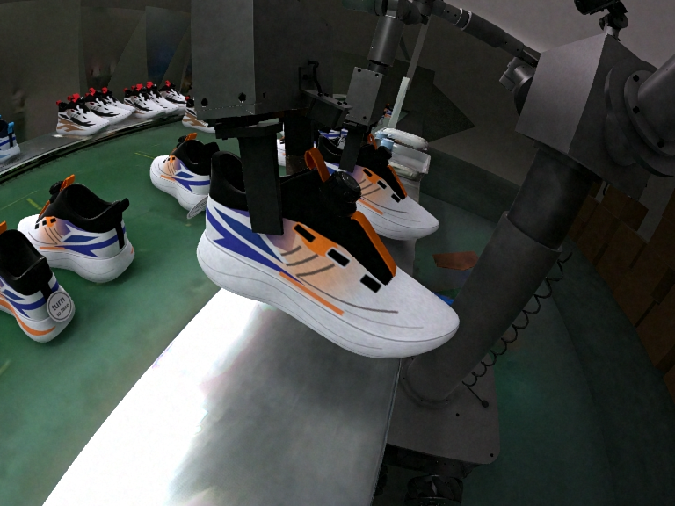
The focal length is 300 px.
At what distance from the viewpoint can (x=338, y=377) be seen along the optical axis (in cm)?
28.6

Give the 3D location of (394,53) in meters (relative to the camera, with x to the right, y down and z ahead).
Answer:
(0.091, -0.322, 0.399)

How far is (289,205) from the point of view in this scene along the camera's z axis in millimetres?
214

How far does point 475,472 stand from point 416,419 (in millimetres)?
500

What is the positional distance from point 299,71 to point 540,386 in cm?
178.6

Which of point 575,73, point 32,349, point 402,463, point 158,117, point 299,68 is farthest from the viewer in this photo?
point 158,117

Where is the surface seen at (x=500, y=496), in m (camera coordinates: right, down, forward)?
(0.621, 0.929, 0.742)

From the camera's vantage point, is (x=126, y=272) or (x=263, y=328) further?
(x=126, y=272)

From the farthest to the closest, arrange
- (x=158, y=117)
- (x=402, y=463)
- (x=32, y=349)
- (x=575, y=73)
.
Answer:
(x=158, y=117) → (x=402, y=463) → (x=575, y=73) → (x=32, y=349)

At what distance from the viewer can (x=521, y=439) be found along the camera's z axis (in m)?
0.970

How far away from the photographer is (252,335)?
0.991 ft

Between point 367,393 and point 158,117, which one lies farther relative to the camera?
point 158,117

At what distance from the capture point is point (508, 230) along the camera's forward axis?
522 millimetres

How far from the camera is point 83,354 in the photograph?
24.5 centimetres

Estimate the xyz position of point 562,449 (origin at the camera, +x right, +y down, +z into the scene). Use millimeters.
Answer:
(1089, 949, 921)

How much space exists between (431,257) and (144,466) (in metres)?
2.118

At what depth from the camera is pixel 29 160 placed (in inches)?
19.10

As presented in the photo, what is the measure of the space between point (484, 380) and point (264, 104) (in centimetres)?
105.1

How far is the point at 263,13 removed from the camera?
0.400 ft

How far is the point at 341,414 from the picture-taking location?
251 mm

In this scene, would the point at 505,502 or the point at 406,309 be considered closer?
the point at 406,309

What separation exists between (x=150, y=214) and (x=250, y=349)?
0.392 m

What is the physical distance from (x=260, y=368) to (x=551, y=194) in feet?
1.782
